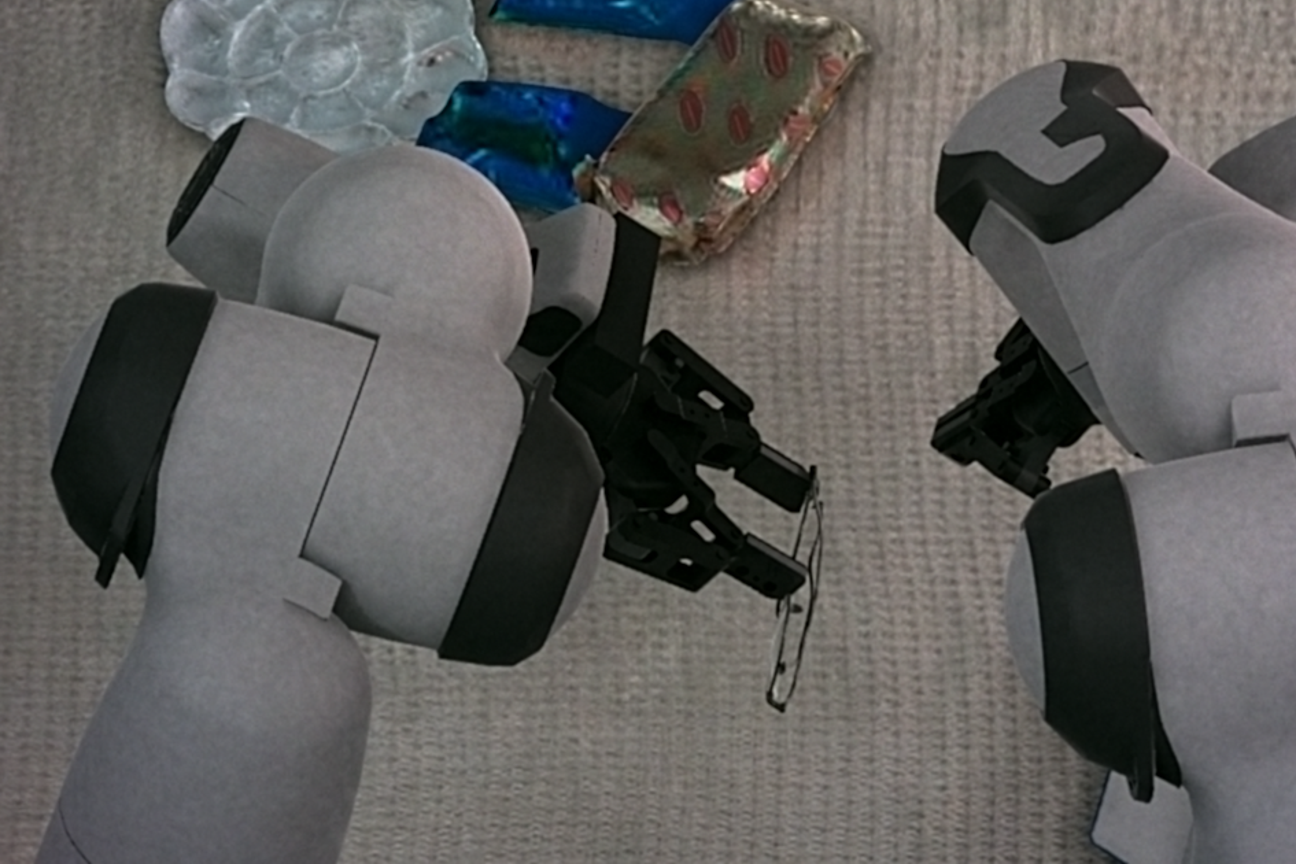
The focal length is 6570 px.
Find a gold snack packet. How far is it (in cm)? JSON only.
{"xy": [785, 82], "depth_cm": 333.9}
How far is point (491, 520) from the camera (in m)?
2.507
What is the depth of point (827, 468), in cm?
325.1
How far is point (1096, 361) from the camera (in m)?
2.555
